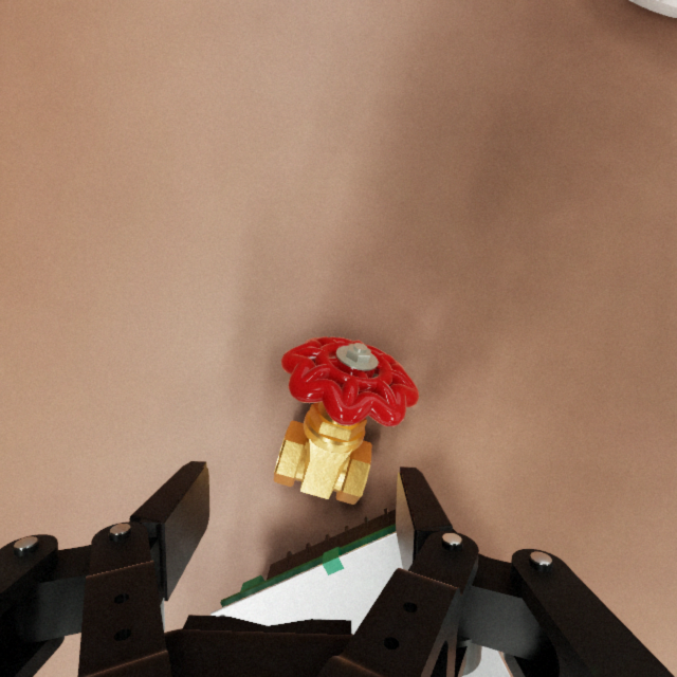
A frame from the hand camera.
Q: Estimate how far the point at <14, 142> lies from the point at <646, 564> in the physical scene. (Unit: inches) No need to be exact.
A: 14 in
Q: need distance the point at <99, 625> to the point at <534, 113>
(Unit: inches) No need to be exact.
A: 9 in
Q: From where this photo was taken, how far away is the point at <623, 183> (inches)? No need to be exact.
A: 8 in
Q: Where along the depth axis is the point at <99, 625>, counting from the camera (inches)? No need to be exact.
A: 3 in
